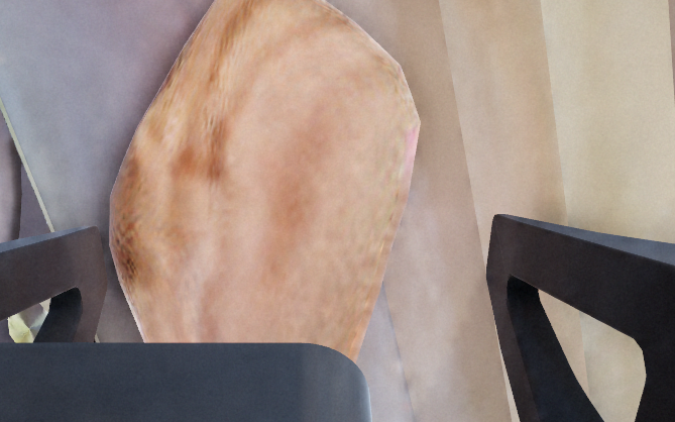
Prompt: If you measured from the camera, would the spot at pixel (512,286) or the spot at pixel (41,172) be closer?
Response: the spot at pixel (512,286)

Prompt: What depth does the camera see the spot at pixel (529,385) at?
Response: about 113 mm

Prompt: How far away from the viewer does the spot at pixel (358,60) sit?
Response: about 122 mm

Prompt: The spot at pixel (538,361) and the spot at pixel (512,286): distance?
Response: about 15 mm

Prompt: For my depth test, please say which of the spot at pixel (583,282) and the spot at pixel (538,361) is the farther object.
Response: the spot at pixel (538,361)

